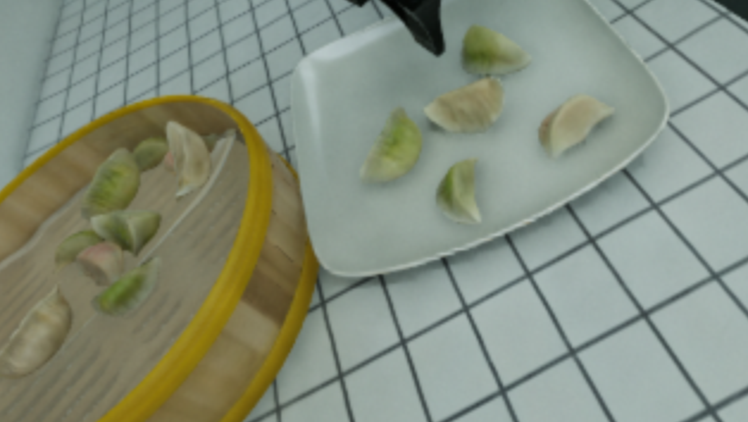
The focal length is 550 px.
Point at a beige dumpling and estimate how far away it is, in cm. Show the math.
Position in the image: (15, 356)
Opposite edges: (19, 324), (57, 352)
Size in pixels = sqrt((57 - 19)**2 + (352 - 324)**2) = 47 px
Real size ~ 2.9 cm
Depth = focal length * real size / size in pixels = 550 * 2.9 / 47 = 33.9 cm
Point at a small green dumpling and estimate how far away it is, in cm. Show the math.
Position in the image: (458, 196)
Opposite edges: (456, 162), (459, 224)
Size in pixels = sqrt((459 - 456)**2 + (224 - 162)**2) = 62 px
Real size ~ 3.7 cm
Depth = focal length * real size / size in pixels = 550 * 3.7 / 62 = 32.8 cm
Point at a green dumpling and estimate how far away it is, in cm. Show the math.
Position in the image: (494, 56)
Opposite edges: (462, 44), (523, 69)
Size in pixels = sqrt((523 - 462)**2 + (69 - 44)**2) = 66 px
Real size ~ 4.7 cm
Depth = focal length * real size / size in pixels = 550 * 4.7 / 66 = 39.2 cm
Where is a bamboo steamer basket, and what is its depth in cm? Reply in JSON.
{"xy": [248, 284], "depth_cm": 29.1}
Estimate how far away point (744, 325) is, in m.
0.25
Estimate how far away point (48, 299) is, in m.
0.35
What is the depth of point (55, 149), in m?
0.42
